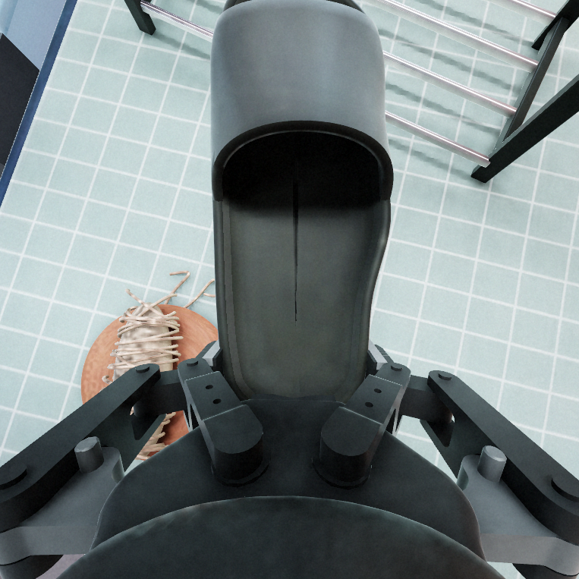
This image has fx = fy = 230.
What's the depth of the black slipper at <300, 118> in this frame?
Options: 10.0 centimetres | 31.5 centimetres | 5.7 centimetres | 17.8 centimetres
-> 10.0 centimetres
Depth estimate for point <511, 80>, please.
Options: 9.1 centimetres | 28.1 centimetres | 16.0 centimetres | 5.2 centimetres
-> 28.1 centimetres
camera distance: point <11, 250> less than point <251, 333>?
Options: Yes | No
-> No
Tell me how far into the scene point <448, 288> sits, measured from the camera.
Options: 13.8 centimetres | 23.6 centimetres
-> 23.6 centimetres
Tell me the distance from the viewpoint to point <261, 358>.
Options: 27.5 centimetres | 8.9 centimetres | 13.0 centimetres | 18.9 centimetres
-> 13.0 centimetres
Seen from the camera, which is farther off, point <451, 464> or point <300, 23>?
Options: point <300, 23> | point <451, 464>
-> point <300, 23>
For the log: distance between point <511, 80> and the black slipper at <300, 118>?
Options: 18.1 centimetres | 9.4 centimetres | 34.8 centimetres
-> 34.8 centimetres
